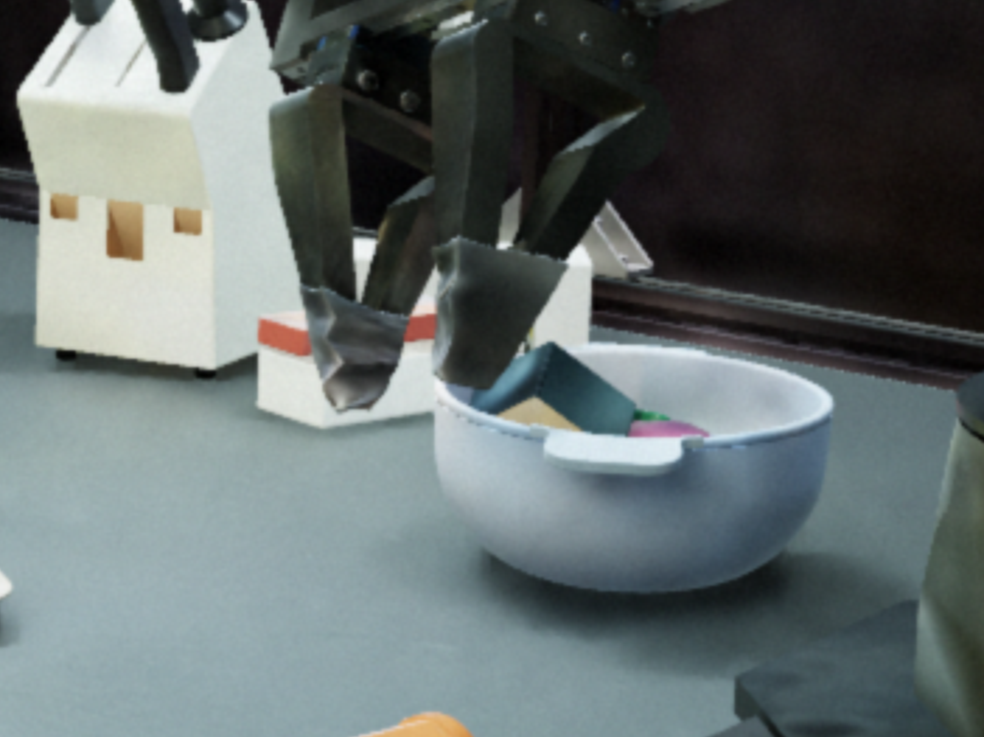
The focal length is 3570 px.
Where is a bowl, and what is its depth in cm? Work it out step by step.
Location: (567, 511)
Endpoints: (437, 467), (827, 467)
Span in the image = 827 - 437 = 390 px
Physical span ≈ 11.3 cm
Depth = focal length * physical span / span in the image = 3570 * 11.3 / 390 = 103.4 cm
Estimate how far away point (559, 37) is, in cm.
80.1
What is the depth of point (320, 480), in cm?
116.7
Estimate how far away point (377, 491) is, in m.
1.155
